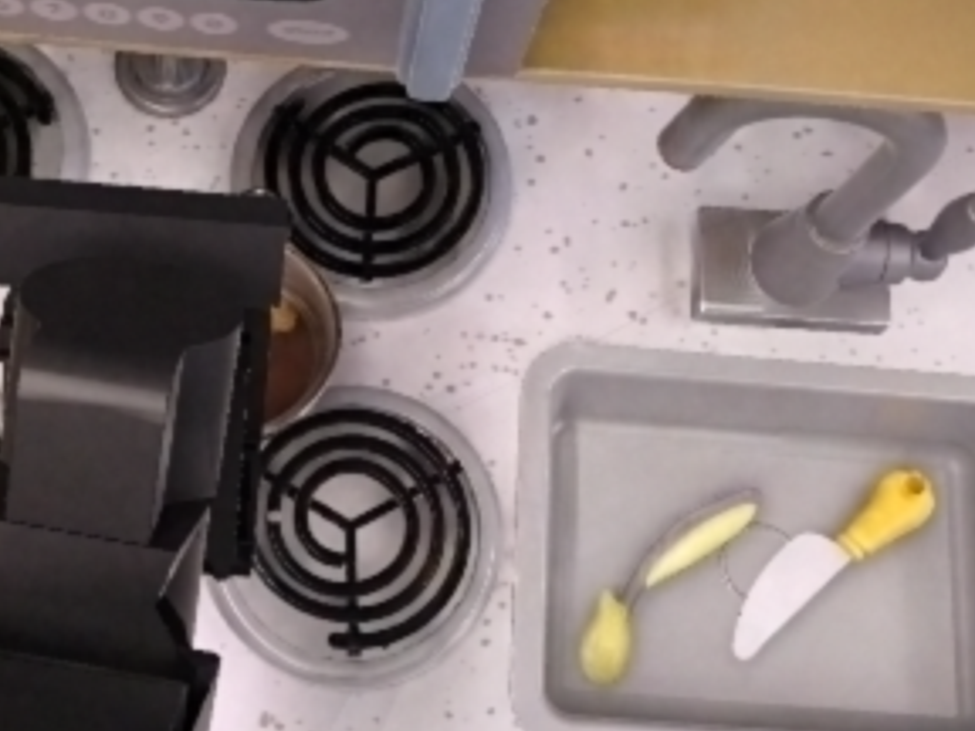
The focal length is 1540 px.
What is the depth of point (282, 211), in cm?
45.0
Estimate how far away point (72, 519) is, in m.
0.368
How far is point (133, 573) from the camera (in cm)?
37.2
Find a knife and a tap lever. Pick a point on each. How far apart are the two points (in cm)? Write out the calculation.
Knife: pixel (797, 560), depth ≈ 76.0 cm
Tap lever: pixel (936, 245), depth ≈ 67.1 cm
Offset across the image ≈ 15.7 cm
Depth offset = 76.0 − 67.1 = 8.9 cm
Straight-line distance = √(offset across the image² + depth offset²) = √(15.7² + 8.9²) = 18.0 cm
